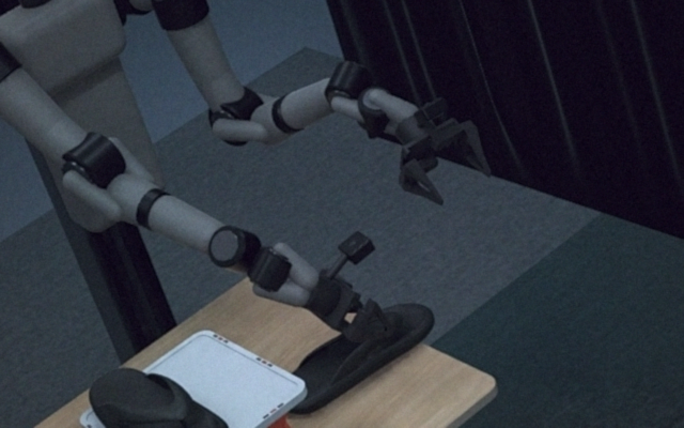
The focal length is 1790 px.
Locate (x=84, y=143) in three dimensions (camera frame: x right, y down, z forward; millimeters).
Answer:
(-393, -107, 2741)

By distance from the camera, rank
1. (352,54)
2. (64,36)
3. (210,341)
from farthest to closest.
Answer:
(352,54) > (64,36) > (210,341)

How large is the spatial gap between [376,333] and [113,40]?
686 mm

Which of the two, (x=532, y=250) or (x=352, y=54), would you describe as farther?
(x=352, y=54)

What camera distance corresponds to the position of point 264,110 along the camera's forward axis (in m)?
2.97

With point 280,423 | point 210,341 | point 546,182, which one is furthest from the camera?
point 546,182

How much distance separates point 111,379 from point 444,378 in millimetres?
495

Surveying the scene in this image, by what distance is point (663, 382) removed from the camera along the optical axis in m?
3.51

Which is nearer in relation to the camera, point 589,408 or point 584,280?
point 589,408

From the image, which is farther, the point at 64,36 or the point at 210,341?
the point at 64,36

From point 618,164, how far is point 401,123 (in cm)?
124.3

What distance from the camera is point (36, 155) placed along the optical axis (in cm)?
318.8

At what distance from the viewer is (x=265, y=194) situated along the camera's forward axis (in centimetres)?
455.8

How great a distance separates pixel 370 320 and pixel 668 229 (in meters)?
1.35

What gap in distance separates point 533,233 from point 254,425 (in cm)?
176.2

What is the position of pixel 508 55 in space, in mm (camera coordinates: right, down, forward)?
(370, -353, 3989)

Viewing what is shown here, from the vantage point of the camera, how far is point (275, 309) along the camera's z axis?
9.693 feet

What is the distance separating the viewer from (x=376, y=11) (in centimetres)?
430.5

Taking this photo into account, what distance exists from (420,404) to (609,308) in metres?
1.21

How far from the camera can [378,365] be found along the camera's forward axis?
2725mm

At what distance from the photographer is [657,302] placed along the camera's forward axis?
373.4cm

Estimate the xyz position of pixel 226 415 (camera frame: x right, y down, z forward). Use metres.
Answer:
(-0.159, 0.276, 2.457)

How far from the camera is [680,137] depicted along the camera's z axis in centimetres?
365.7
